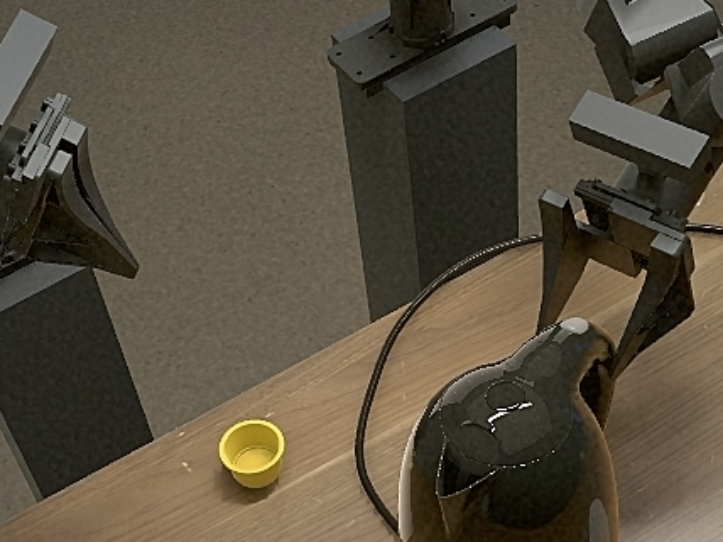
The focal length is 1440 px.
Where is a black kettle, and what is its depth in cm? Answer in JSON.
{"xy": [531, 476], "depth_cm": 92.0}
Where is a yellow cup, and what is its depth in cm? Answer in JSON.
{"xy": [264, 439], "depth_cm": 121.3}
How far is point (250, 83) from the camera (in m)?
2.845
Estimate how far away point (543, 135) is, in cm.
263.6
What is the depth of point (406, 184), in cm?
156.1
